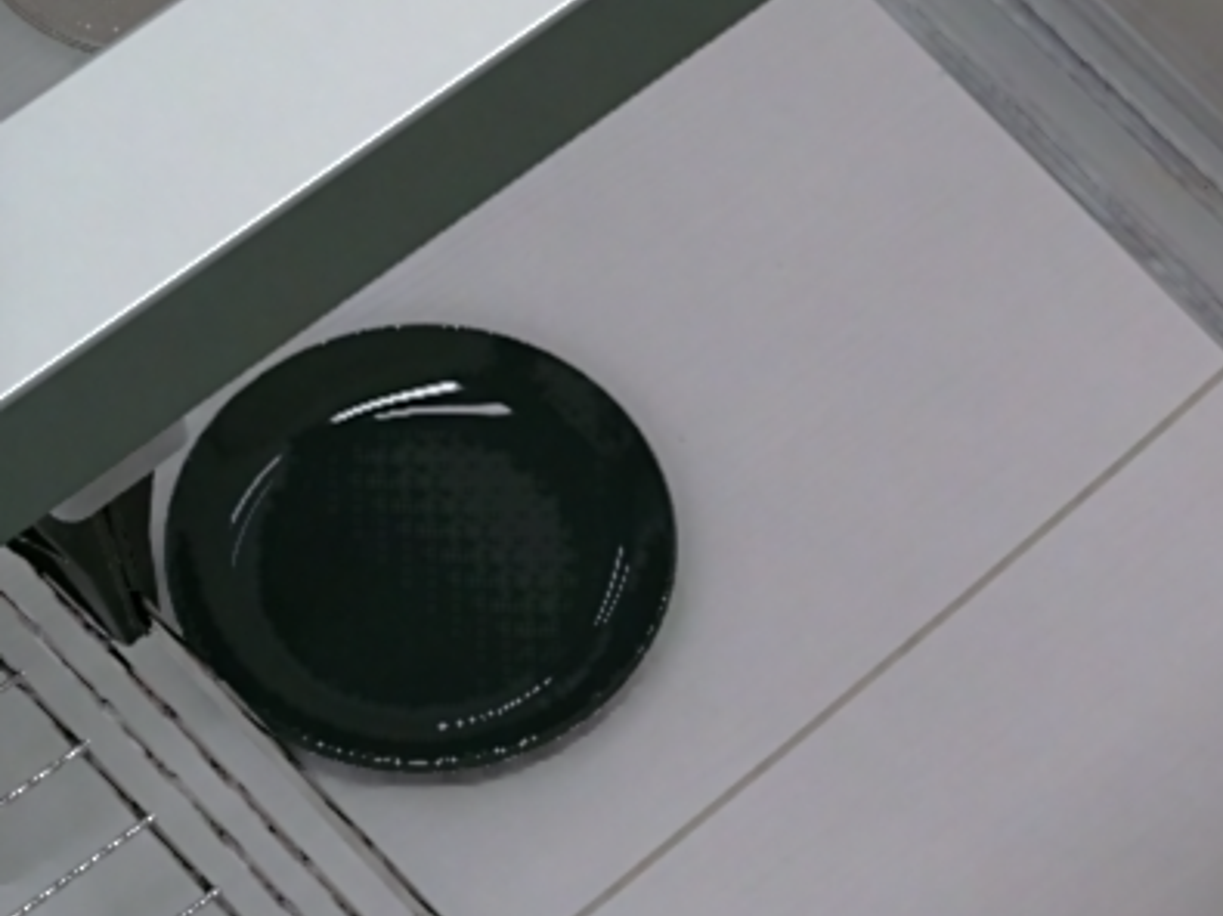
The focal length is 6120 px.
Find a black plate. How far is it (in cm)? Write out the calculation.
Pixel: (323, 496)
Edges: (164, 547), (678, 547)
Size in pixels = 678 - 164 = 514 px
Actual size ≈ 15.3 cm
Depth = focal length · actual size / size in pixels = 6120 · 15.3 / 514 = 182.2 cm
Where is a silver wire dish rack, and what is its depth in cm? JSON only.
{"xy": [425, 914], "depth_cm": 161.6}
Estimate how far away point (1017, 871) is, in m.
1.825
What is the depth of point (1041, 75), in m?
1.999
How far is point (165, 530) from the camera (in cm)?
183.4
